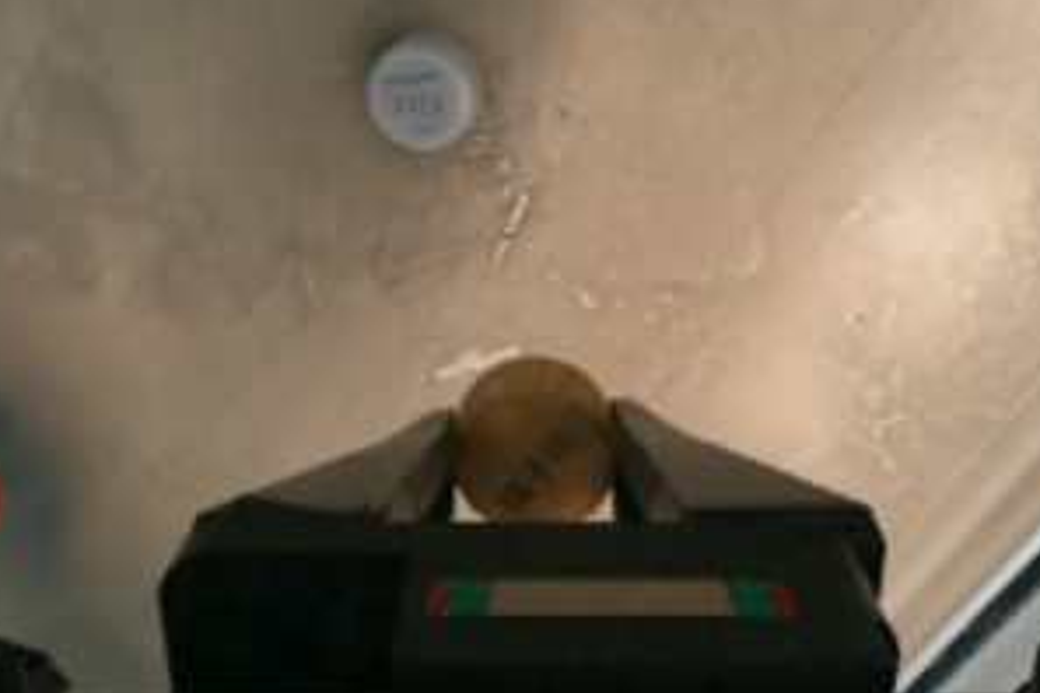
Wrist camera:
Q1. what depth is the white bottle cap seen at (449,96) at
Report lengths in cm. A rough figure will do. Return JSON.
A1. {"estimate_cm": 26}

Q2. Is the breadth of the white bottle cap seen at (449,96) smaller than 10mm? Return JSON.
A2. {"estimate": false}

